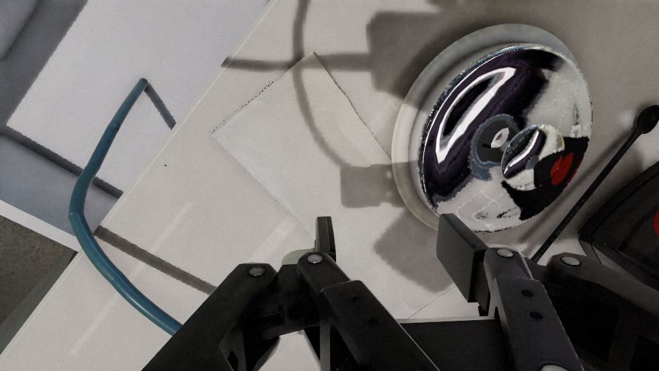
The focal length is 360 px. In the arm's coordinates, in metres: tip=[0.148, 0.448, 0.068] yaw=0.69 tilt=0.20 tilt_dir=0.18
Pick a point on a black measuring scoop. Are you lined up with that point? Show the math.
Black measuring scoop: pixel (650, 120)
Where the gripper would land: (336, 166)
Offset right in the image ~ 0.263 m
Offset up in the image ~ 0.017 m
Image right, in the arm's axes = (cos(yaw), sin(yaw)) = (cos(0.69), sin(0.69)) = (0.771, 0.637)
Image up, in the arm's axes = (-sin(yaw), cos(yaw)) = (-0.637, 0.771)
Move = offset right * image right + offset up * image up = 0.263 * (0.771, 0.637) + 0.017 * (-0.637, 0.771) = (0.192, 0.181) m
New position = tip + move = (0.148, 0.448) + (0.192, 0.181) = (0.340, 0.629) m
Length of the move = sqrt(0.192**2 + 0.181**2) = 0.264 m
Lined up (within 0.02 m)? 0.264 >= 0.02, so no
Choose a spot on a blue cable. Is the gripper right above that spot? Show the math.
Blue cable: pixel (172, 328)
Where the gripper would land: (336, 166)
Offset right in the image ~ -0.113 m
Offset up in the image ~ -0.079 m
Image right, in the arm's axes = (cos(yaw), sin(yaw)) = (cos(0.69), sin(0.69)) = (0.771, 0.637)
Image up, in the arm's axes = (-sin(yaw), cos(yaw)) = (-0.637, 0.771)
Move = offset right * image right + offset up * image up = -0.113 * (0.771, 0.637) + (-0.079) * (-0.637, 0.771) = (-0.037, -0.133) m
New position = tip + move = (0.148, 0.448) + (-0.037, -0.133) = (0.111, 0.315) m
Length of the move = sqrt((-0.037)**2 + (-0.133)**2) = 0.138 m
Lined up (within 0.02 m)? 0.138 >= 0.02, so no
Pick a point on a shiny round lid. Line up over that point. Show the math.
Shiny round lid: pixel (529, 137)
Where the gripper would land: (336, 166)
Offset right in the image ~ 0.103 m
Offset up in the image ~ 0.028 m
Image right, in the arm's axes = (cos(yaw), sin(yaw)) = (cos(0.69), sin(0.69)) = (0.771, 0.637)
Image up, in the arm's axes = (-sin(yaw), cos(yaw)) = (-0.637, 0.771)
Move = offset right * image right + offset up * image up = 0.103 * (0.771, 0.637) + 0.028 * (-0.637, 0.771) = (0.062, 0.087) m
New position = tip + move = (0.148, 0.448) + (0.062, 0.087) = (0.210, 0.535) m
Length of the move = sqrt(0.062**2 + 0.087**2) = 0.107 m
Lined up before moving (within 0.02 m)? 0.107 >= 0.02, so no
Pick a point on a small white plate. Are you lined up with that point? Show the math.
Small white plate: pixel (508, 31)
Where the gripper would land: (336, 166)
Offset right in the image ~ 0.108 m
Offset up in the image ~ 0.085 m
Image right, in the arm's axes = (cos(yaw), sin(yaw)) = (cos(0.69), sin(0.69)) = (0.771, 0.637)
Image up, in the arm's axes = (-sin(yaw), cos(yaw)) = (-0.637, 0.771)
Move = offset right * image right + offset up * image up = 0.108 * (0.771, 0.637) + 0.085 * (-0.637, 0.771) = (0.029, 0.134) m
New position = tip + move = (0.148, 0.448) + (0.029, 0.134) = (0.177, 0.582) m
Length of the move = sqrt(0.029**2 + 0.134**2) = 0.137 m
Lined up (within 0.02 m)? 0.137 >= 0.02, so no
